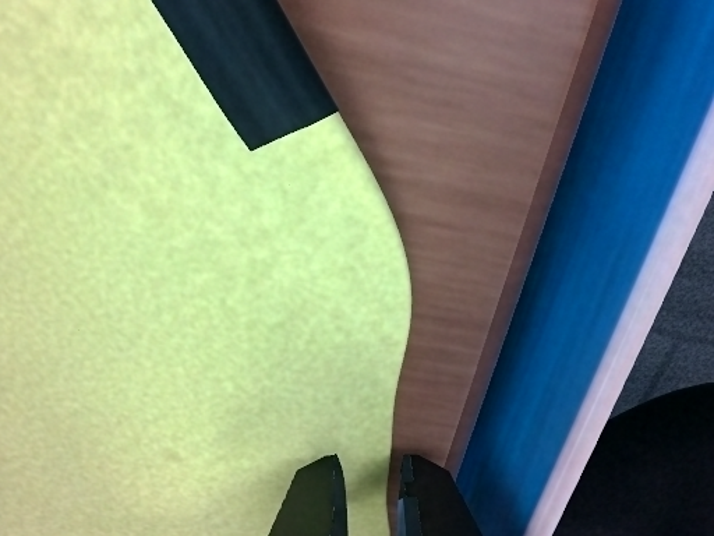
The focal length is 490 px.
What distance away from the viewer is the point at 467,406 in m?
0.114

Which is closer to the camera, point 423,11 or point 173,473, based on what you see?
point 423,11

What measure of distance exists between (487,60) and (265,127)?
4.0 cm

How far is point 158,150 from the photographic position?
8.6 centimetres

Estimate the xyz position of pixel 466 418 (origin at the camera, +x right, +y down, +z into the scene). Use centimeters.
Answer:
(2.6, 3.6, 11.6)

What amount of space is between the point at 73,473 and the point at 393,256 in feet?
0.305

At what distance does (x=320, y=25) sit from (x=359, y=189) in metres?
0.028

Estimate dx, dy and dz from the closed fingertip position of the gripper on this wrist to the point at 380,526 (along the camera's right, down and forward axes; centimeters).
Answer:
(0.3, 1.4, 0.7)

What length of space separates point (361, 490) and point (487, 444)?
33 millimetres

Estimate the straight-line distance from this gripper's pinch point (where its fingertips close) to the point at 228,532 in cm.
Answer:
3.9

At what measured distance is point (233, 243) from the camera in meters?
0.094

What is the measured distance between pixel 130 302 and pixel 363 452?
6.3cm

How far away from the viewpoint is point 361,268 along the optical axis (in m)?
0.097

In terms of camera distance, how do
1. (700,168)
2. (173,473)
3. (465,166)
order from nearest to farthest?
(700,168)
(465,166)
(173,473)

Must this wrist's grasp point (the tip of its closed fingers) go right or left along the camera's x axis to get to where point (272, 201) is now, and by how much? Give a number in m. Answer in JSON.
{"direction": "left", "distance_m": 0.019}

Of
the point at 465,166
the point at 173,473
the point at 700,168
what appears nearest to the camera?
the point at 700,168

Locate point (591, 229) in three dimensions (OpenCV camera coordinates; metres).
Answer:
(0.044, -0.007, 0.092)

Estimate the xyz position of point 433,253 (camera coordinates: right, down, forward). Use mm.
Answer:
(15, -3, 99)

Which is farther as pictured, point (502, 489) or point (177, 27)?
point (502, 489)

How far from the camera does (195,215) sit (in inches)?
3.61

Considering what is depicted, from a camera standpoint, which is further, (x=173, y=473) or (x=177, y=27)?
(x=173, y=473)

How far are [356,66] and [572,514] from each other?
1.485 feet

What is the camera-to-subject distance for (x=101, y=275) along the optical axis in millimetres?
97

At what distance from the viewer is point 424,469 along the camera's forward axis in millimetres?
111

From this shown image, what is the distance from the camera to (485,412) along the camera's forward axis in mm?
126

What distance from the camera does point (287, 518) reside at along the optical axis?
0.322 feet

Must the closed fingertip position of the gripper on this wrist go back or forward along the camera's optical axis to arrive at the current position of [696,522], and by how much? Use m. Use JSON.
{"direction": "forward", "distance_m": 0.303}
